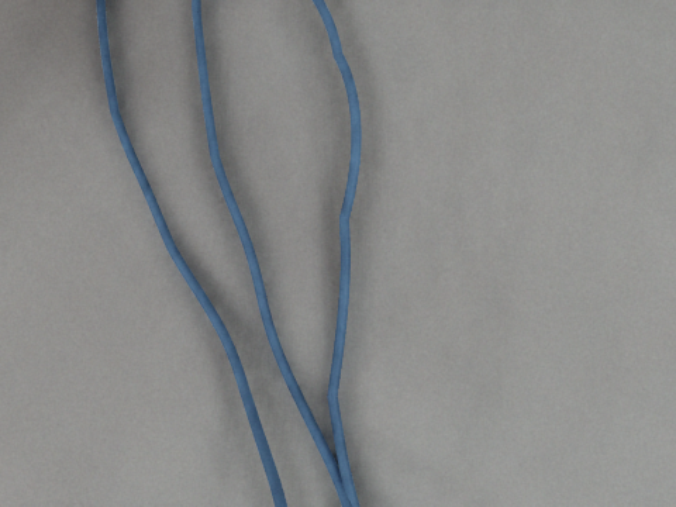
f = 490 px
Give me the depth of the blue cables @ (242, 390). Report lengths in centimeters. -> 13 centimeters
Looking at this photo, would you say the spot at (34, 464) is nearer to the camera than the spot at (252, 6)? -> yes
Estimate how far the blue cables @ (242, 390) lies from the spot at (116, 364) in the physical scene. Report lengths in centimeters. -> 4 centimeters
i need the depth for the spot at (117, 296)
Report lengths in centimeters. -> 14 centimeters
